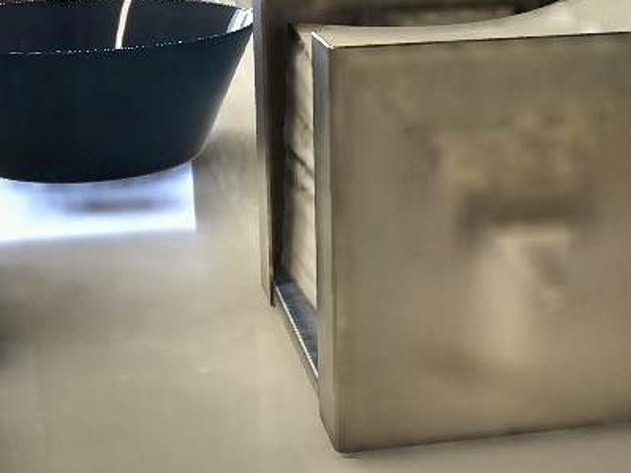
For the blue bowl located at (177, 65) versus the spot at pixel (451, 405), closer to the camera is the spot at pixel (451, 405).
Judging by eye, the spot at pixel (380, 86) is 33 centimeters from the camera.
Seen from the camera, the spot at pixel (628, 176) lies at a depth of 35 centimeters.
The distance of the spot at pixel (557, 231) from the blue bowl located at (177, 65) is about 29 centimeters.
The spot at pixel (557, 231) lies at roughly 35 centimeters from the camera.
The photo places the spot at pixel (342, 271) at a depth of 34 centimeters.
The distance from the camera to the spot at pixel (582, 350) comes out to 36 centimeters.
